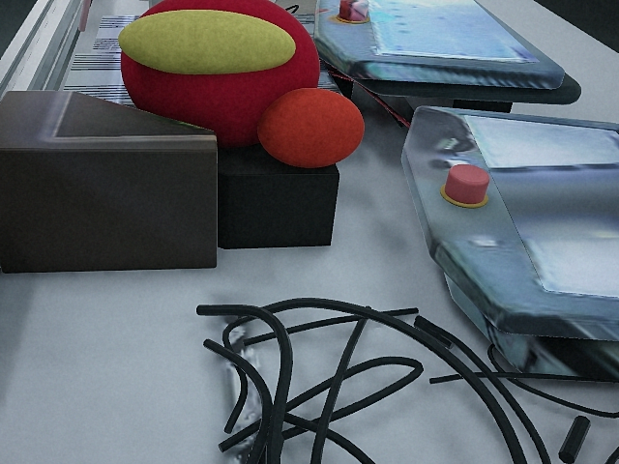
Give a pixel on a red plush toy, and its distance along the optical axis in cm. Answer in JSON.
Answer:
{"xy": [185, 72], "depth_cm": 42.3}

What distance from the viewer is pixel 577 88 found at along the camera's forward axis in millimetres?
596

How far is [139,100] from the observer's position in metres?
0.452

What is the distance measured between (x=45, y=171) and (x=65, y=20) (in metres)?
0.372

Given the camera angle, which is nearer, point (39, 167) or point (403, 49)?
point (39, 167)

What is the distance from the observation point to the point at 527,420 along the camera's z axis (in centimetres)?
35.0

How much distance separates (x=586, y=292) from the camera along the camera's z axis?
1.271ft

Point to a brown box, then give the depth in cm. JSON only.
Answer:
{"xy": [58, 165], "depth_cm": 40.5}

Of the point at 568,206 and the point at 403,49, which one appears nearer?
the point at 568,206

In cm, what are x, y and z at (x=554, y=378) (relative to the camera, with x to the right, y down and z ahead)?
(15.4, 9.2, 39.5)

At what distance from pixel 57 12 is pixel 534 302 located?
0.609m

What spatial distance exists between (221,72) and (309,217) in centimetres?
13.1

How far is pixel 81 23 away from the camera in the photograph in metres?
0.469

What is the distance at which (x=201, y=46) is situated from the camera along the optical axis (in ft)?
1.340

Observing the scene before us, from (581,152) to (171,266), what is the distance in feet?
1.192

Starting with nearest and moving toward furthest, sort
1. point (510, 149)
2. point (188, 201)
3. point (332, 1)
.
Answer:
point (188, 201), point (510, 149), point (332, 1)

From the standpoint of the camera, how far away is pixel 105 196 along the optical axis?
423 millimetres

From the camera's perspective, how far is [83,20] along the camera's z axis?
46.8cm

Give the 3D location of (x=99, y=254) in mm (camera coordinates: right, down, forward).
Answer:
(-150, 16, 449)
